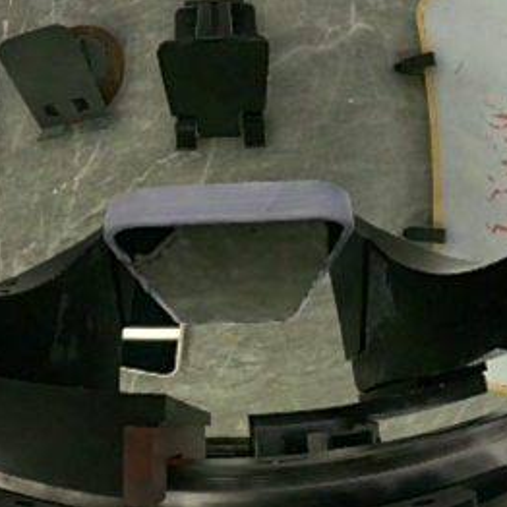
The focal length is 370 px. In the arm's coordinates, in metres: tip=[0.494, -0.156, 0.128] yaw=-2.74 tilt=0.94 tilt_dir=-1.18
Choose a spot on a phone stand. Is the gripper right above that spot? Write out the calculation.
Phone stand: at (43, 59)
Going straight down, the gripper lands at: (231, 198)
Error right in the image ≈ -0.135 m
Error up in the image ≈ 0.112 m
Image right, in the arm's axes = (cos(yaw), sin(yaw)) = (cos(-2.74), sin(-2.74)) = (-0.920, -0.391)
Image up, in the arm's axes = (-sin(yaw), cos(yaw)) = (0.391, -0.920)
Move = error right × image right + error up × image up = -0.135 × (-0.920, -0.391) + 0.112 × (0.391, -0.920) = (0.168, -0.050) m
Target = tip + move = (0.494, -0.156) + (0.168, -0.050) = (0.662, -0.206) m
Distance to move = √(0.168² + (-0.050)²) = 0.175 m
Lined up (within 0.02 m)? 0.175 ≥ 0.02, so no
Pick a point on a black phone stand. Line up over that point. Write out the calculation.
Black phone stand: at (206, 86)
Going straight down, the gripper lands at: (231, 198)
Error right in the image ≈ -0.013 m
Error up in the image ≈ 0.076 m
Image right, in the arm's axes = (cos(yaw), sin(yaw)) = (cos(-2.74), sin(-2.74)) = (-0.920, -0.391)
Image up, in the arm's axes = (-sin(yaw), cos(yaw)) = (0.391, -0.920)
Move = error right × image right + error up × image up = -0.013 × (-0.920, -0.391) + 0.076 × (0.391, -0.920) = (0.042, -0.065) m
Target = tip + move = (0.494, -0.156) + (0.042, -0.065) = (0.536, -0.221) m
Distance to move = √(0.042² + (-0.065)²) = 0.077 m
Lined up to begin with (within 0.02 m)? 0.077 ≥ 0.02, so no
